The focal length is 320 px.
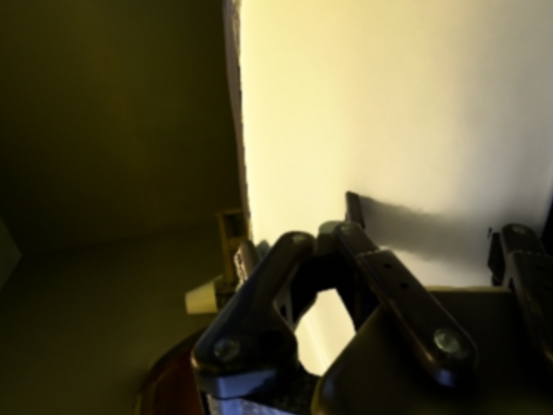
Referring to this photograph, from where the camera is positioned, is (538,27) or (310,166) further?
(310,166)

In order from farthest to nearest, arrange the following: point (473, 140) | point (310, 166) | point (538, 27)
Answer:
point (310, 166)
point (473, 140)
point (538, 27)

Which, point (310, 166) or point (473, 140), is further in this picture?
point (310, 166)

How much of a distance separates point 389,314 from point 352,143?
0.289 ft

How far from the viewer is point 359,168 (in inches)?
5.80

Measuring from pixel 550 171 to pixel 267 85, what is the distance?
16.5 centimetres

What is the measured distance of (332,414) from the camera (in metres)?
0.066

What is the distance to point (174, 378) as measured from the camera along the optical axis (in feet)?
6.080

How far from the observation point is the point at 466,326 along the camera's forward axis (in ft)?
0.254

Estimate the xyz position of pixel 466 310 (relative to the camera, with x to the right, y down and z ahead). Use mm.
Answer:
(51, 27, 82)

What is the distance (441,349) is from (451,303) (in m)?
0.024

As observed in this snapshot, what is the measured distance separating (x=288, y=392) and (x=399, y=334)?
29 mm

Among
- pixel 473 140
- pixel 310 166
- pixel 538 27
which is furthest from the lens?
pixel 310 166

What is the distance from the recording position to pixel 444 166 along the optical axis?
116 mm

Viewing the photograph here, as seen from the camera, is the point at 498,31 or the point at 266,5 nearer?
the point at 498,31

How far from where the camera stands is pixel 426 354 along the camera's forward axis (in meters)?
0.067

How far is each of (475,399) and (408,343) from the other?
16mm

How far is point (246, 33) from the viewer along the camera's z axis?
242mm

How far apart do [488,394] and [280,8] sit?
0.658 ft

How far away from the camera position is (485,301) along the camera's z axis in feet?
0.274

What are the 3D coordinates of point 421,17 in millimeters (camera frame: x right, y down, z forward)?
(55, -71, 105)

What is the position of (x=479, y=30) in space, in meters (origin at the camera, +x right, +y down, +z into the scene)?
(0.069, -0.060, 0.093)

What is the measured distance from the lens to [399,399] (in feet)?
0.213
